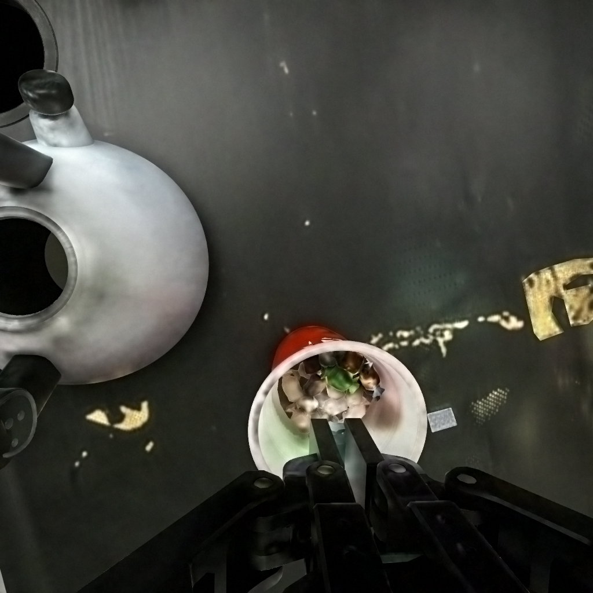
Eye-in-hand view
(1) What's the depth of the dark brown sweet at (314,363) in this frame? No need to be exact.
Solution: 8 inches.
(2) From the camera's point of view, is the green sweet at (341,376) more than 6 inches away? True or false?
Solution: True.
(3) Need the farther of the point at (92,259) and the point at (482,113) from the camera.
Solution: The point at (482,113).
(4) please estimate depth for the point at (225,233)
No need to be exact.
Solution: 10 inches.
(5) Determine whether the point at (454,34) is positioned at a distance of less than 8 inches from the camera. True or false?
Solution: False.
(6) The point at (66,5) is how far from the camera? No need to be exact.
Solution: 9 inches.
(7) What is the distance between the point at (566,77) and the green sweet at (341,376), measured point to point? No need to be exact.
Solution: 10 inches.
(8) What depth would a depth sensor at the camera report for the point at (510,123)? No need to be exact.
Solution: 11 inches.
